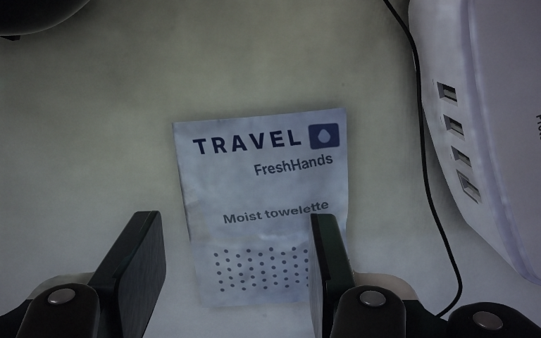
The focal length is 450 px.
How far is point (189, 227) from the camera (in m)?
0.17
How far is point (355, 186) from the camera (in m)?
0.16
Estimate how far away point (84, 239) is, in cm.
16.8
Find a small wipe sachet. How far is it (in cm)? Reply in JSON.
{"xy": [265, 234], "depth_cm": 16.4}
